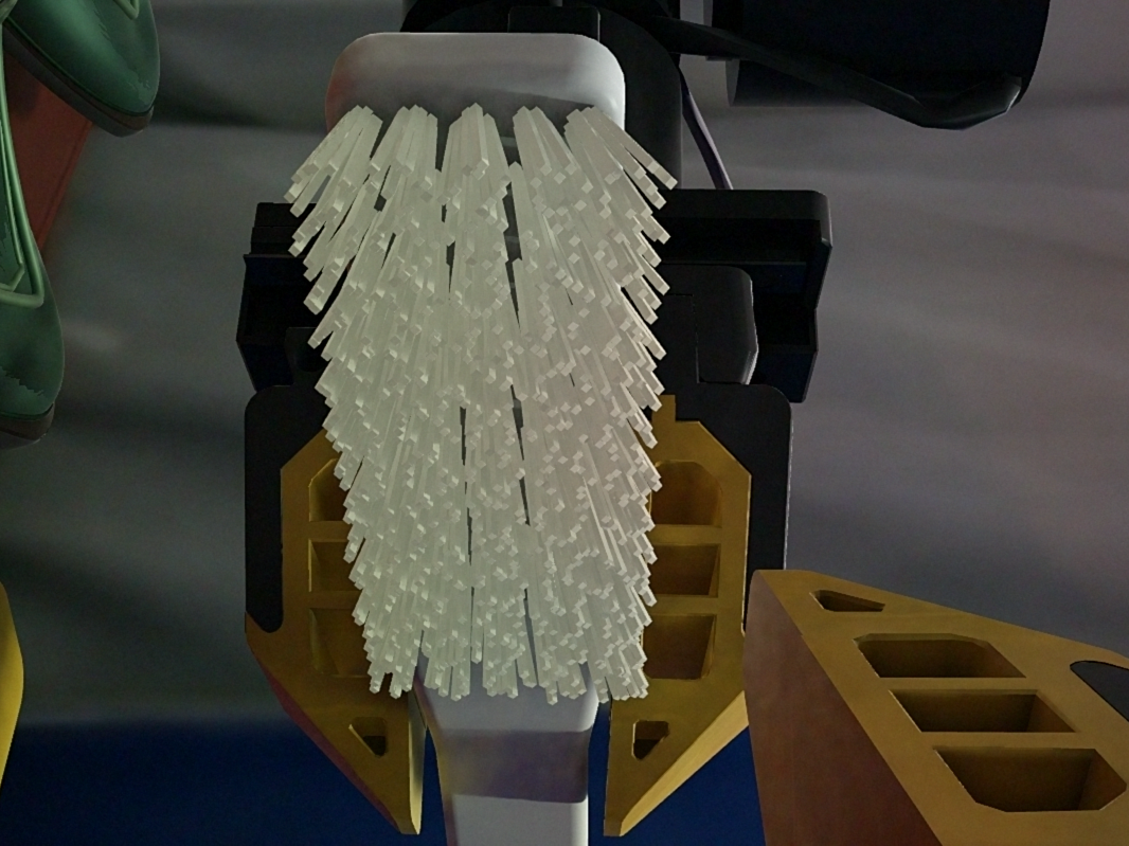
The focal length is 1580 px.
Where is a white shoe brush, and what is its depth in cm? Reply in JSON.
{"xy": [483, 213], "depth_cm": 14.9}
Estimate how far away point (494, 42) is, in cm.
16.1
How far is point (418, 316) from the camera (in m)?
0.162
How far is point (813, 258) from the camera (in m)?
0.261
